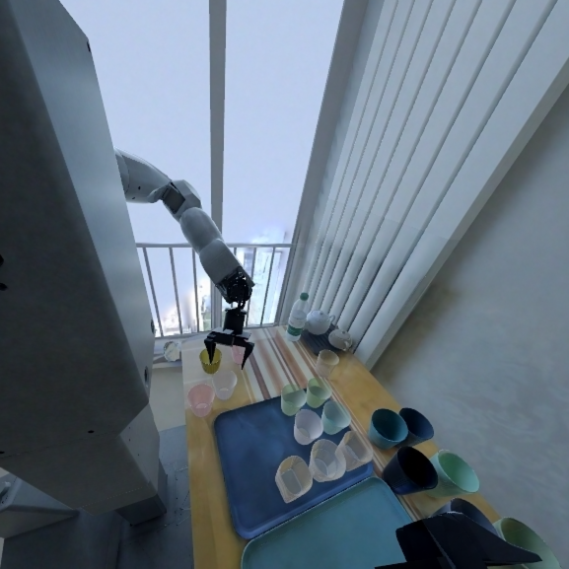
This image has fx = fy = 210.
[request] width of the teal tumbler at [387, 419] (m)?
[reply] 0.109 metres
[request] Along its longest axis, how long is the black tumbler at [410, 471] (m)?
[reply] 0.115 metres
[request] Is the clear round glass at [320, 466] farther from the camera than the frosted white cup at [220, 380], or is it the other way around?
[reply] the frosted white cup
